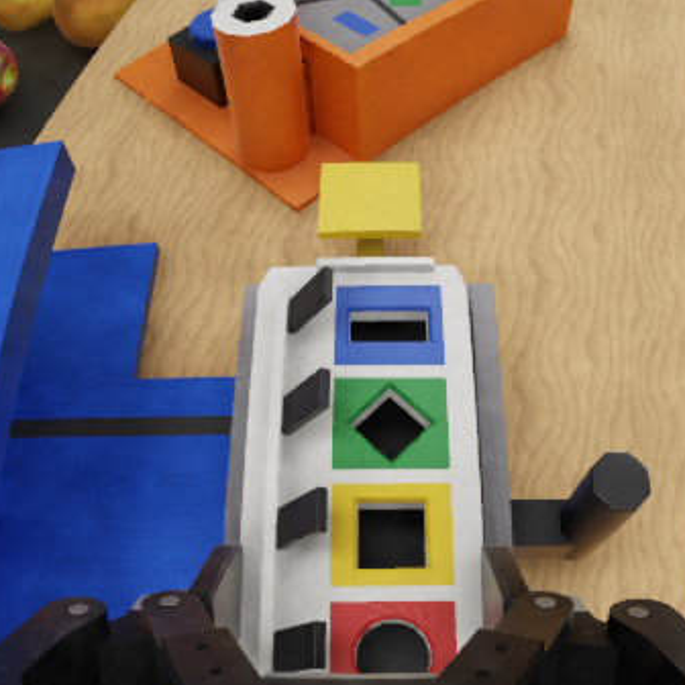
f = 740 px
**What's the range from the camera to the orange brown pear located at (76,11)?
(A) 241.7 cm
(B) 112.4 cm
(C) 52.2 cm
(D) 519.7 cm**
(C)

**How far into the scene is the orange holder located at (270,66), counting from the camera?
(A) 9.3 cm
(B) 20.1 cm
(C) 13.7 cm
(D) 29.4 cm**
(D)

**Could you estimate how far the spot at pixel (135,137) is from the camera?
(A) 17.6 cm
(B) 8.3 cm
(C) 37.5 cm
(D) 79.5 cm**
(C)

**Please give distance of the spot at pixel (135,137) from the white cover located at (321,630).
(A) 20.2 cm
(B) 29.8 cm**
(B)

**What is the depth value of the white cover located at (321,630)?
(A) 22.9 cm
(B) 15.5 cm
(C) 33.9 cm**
(B)

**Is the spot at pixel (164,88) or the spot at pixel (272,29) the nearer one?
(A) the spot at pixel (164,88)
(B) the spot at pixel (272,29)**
(B)

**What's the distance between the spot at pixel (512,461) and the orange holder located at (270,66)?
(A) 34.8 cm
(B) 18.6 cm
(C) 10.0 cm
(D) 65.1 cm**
(B)

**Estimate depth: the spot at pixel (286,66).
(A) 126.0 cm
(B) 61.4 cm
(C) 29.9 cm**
(C)

